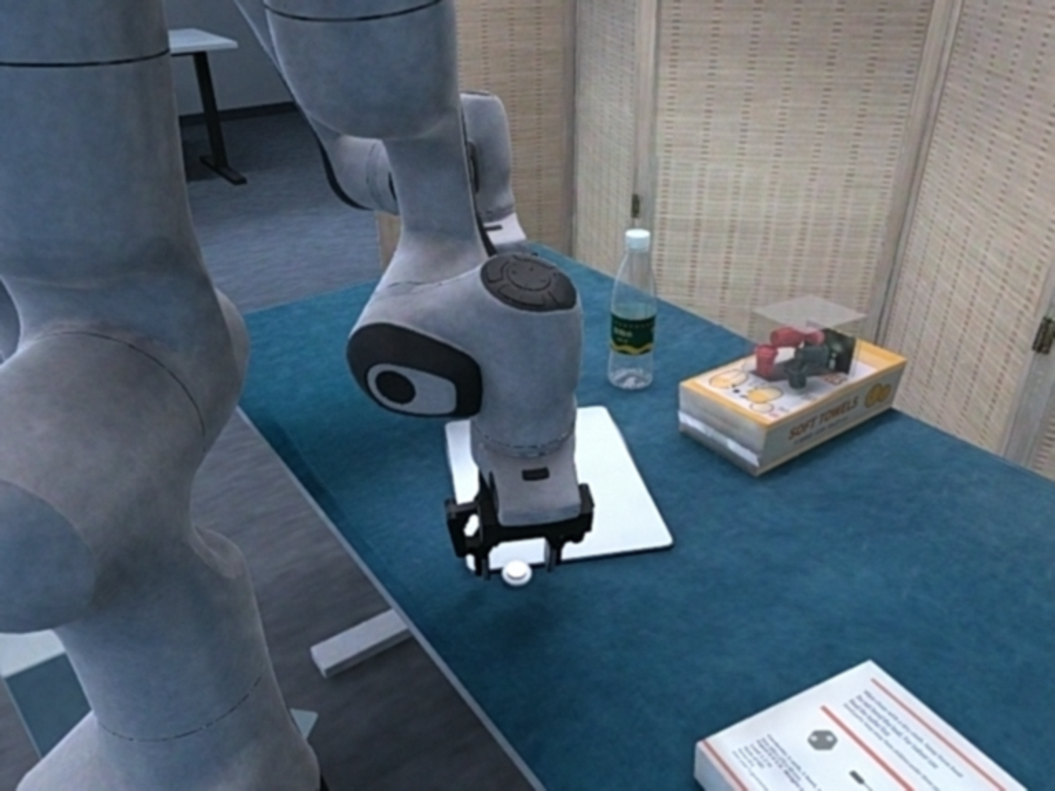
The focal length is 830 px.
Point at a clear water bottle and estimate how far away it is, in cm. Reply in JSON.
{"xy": [625, 320], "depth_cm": 110.7}
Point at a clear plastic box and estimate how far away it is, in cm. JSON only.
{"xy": [816, 335], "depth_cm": 96.0}
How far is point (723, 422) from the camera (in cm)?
99.2
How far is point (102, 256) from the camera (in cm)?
36.1
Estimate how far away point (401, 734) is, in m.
1.52
